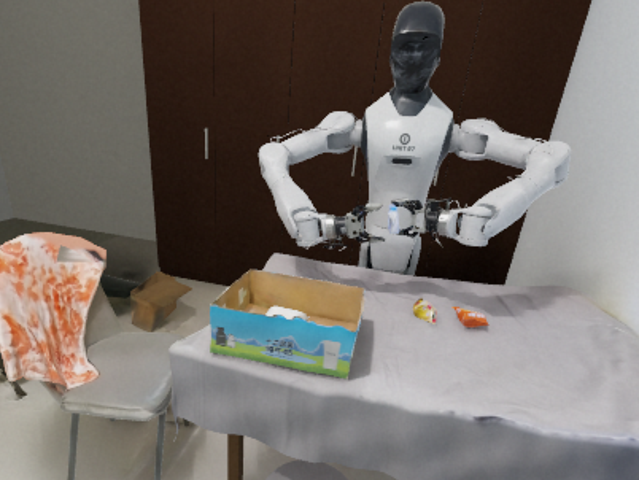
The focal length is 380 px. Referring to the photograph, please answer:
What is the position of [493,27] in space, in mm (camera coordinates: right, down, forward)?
(902, -1092, 2111)

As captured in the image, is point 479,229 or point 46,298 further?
point 46,298

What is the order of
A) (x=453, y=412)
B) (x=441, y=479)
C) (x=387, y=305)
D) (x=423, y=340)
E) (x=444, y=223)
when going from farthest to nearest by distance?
(x=387, y=305), (x=444, y=223), (x=423, y=340), (x=441, y=479), (x=453, y=412)

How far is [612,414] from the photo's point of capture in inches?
31.15

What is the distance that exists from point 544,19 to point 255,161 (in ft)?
5.75

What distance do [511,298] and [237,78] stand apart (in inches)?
79.42

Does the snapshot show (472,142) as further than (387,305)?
Yes

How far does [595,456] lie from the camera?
73.9 cm

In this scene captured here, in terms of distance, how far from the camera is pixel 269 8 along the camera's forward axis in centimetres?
229.6

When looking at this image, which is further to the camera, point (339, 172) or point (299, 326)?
point (339, 172)

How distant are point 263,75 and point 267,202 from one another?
0.79 meters

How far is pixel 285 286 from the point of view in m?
1.09

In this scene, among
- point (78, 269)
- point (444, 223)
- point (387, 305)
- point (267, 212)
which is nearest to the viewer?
point (444, 223)

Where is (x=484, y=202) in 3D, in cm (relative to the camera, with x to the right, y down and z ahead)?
(46.5, -9.8, 110.8)

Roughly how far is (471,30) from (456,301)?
1593 millimetres

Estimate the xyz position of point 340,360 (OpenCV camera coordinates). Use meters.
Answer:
(0.046, 0.272, 0.827)

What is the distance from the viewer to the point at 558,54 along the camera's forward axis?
2087 mm

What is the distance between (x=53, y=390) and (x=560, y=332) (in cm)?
150.9

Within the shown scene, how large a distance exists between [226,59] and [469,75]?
4.712ft

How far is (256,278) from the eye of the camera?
109.6 cm

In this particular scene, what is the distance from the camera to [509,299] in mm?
1333

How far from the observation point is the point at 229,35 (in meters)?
2.38

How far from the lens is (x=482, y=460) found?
79.8cm
